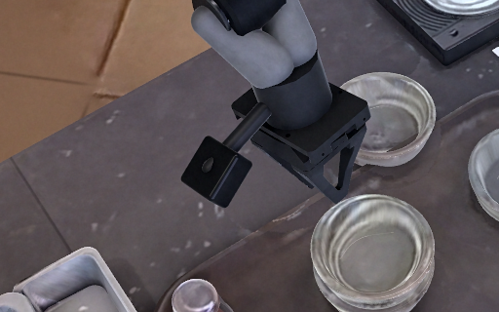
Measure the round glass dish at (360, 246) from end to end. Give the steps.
True size ≈ 10.5 cm
Edges: (331, 207), (414, 290)
Apparent size = √((414 − 331)² + (290 − 207)²) = 117 px
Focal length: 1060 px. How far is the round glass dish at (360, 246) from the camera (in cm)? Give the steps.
Depth = focal length × true size ÷ apparent size = 1060 × 10.5 ÷ 117 = 95.1 cm
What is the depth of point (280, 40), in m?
0.79
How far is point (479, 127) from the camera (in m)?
1.03
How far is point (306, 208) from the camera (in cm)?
98.7
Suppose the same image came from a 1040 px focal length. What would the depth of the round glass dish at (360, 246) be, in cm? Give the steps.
Depth = focal length × true size ÷ apparent size = 1040 × 10.5 ÷ 117 = 93.3 cm
